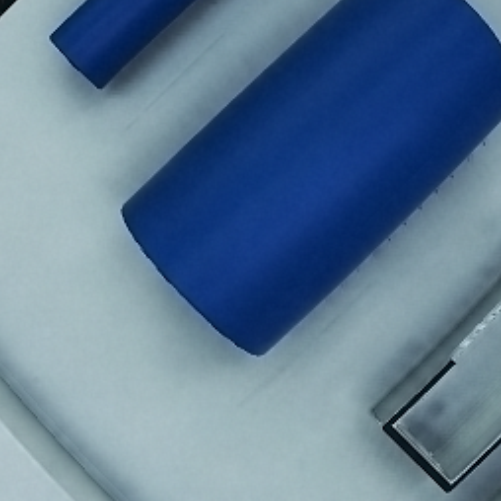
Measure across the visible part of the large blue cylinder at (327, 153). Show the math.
Real span ≈ 3.0 cm
Opposite edges: (256, 78), (398, 227)
Span in the image = √((398 - 256)² + (227 - 78)²) = 206 px
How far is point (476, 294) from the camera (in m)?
0.107
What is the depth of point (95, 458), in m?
0.112
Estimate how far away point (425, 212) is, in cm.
10.9
